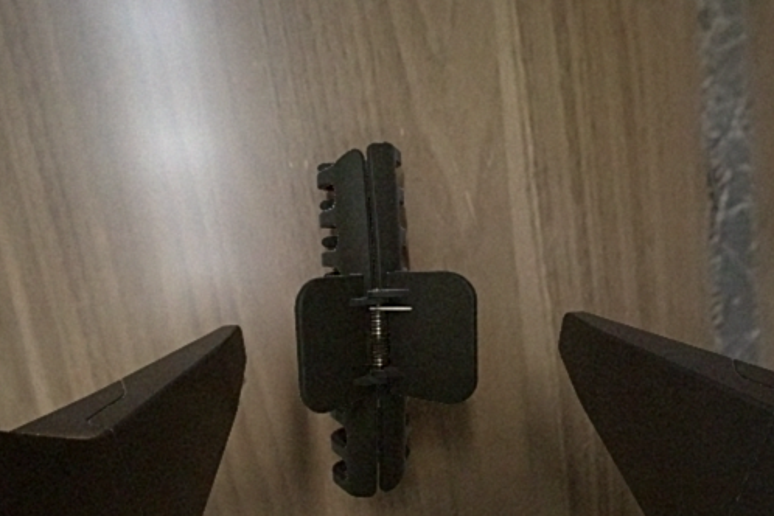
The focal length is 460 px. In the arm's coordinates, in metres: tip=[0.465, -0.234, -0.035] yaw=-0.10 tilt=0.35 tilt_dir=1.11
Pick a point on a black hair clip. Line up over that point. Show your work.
Black hair clip: pixel (414, 348)
Where the gripper would land: (388, 330)
Error right in the picture: about 0.005 m
Error up in the picture: about -0.004 m
Picture right, in the arm's axes = (cos(yaw), sin(yaw)) = (cos(-0.10), sin(-0.10)) = (0.995, -0.100)
Picture up, in the arm's axes = (-sin(yaw), cos(yaw)) = (0.100, 0.995)
Move = error right * picture right + error up * picture up = 0.005 * (0.995, -0.100) + (-0.004) * (0.100, 0.995) = (0.005, -0.004) m
Goal = tip + move = (0.465, -0.234) + (0.005, -0.004) = (0.470, -0.238) m
Length of the move = sqrt(0.005^2 + (-0.004)^2) = 0.006 m
Lined up before moving (within 0.02 m)? 0.006 < 0.02, so yes
